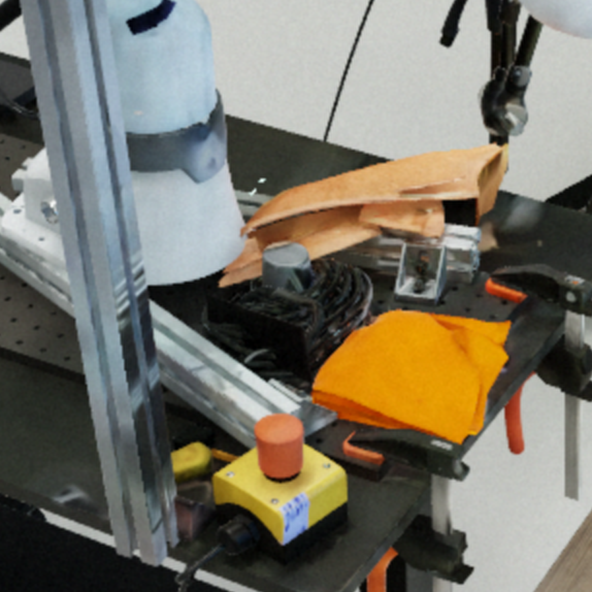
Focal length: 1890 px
width of the yellow emergency stop box at (264, 488) in scene	0.3ft
distance between the yellow emergency stop box at (264, 488) and the clamp at (433, 540)	0.6ft
